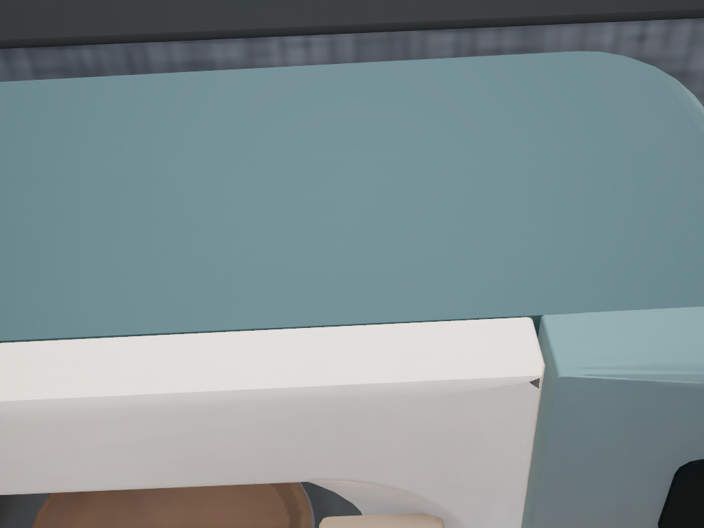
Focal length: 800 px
sensor-to-spot at (115,226) distance (millimeters):
127
camera depth of the spot at (295,399) (millimeters):
100
the spot at (409,278) depth (millimeters):
113
distant one of the spot at (527,143), the spot at (463,493):
spot at (527,143)
sensor-to-spot at (629,190) distance (millimeters):
127
